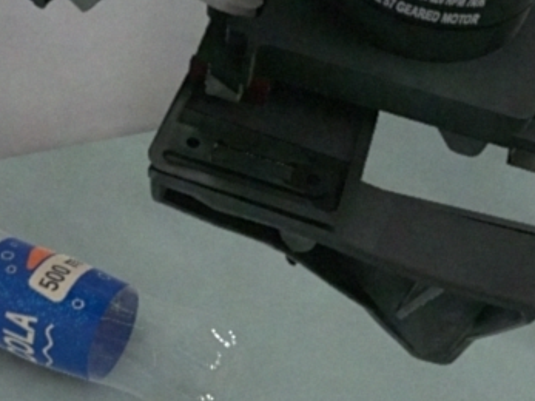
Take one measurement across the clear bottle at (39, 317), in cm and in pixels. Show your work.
Actual span ≈ 5.8 cm
Edges: (24, 358), (64, 255)
Span in pixels = sqrt((64 - 24)^2 + (358 - 255)^2) = 110 px
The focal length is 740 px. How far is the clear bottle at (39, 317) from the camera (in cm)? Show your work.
Distance = focal length * actual span / span in pixels = 740 * 5.8 / 110 = 39.0 cm
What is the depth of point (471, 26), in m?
0.169
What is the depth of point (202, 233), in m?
0.532
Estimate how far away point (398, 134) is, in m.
0.709
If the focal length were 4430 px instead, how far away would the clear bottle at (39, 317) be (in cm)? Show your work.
Distance = focal length * actual span / span in pixels = 4430 * 5.8 / 110 = 233.6 cm
